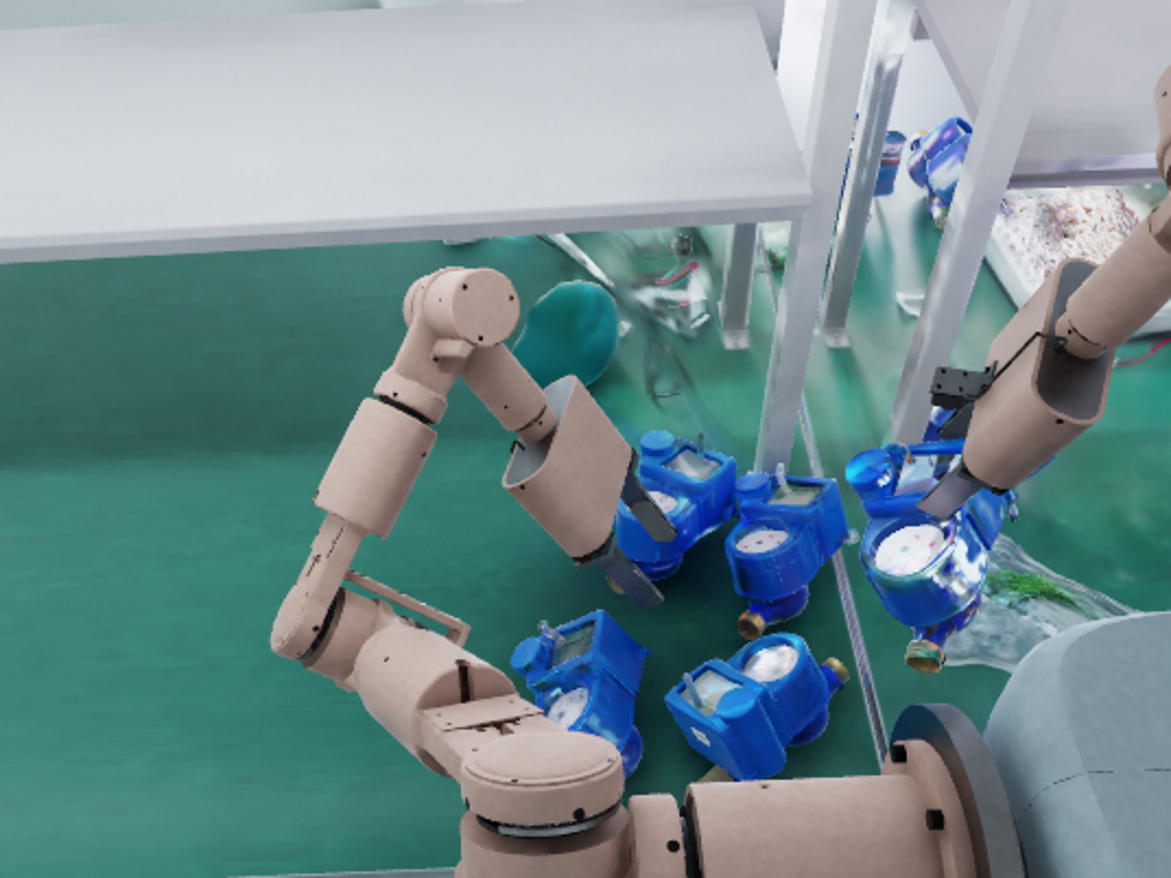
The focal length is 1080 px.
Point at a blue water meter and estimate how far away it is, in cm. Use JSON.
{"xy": [770, 704], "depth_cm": 103.5}
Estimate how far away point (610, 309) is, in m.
1.458
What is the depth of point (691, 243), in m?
1.641
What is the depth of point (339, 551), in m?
0.829
